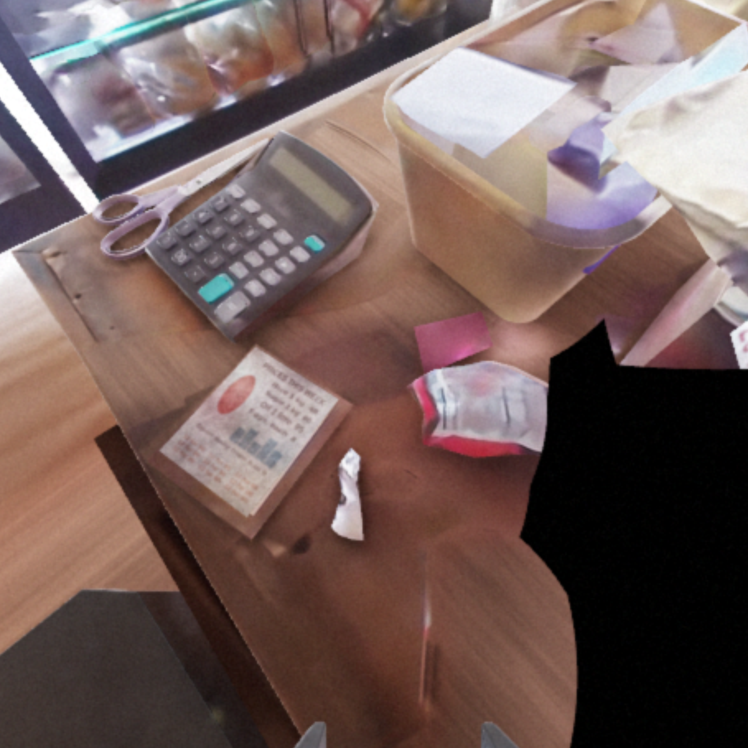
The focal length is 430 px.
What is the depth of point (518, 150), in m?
0.28
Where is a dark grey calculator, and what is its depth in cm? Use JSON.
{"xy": [303, 239], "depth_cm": 32.4}
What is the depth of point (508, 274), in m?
0.26
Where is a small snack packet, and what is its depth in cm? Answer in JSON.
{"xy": [491, 402], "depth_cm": 24.5}
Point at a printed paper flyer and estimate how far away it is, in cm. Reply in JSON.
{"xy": [243, 424], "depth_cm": 28.0}
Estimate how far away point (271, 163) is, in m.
0.35
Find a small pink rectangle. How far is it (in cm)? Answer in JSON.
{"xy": [439, 348], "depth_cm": 30.4}
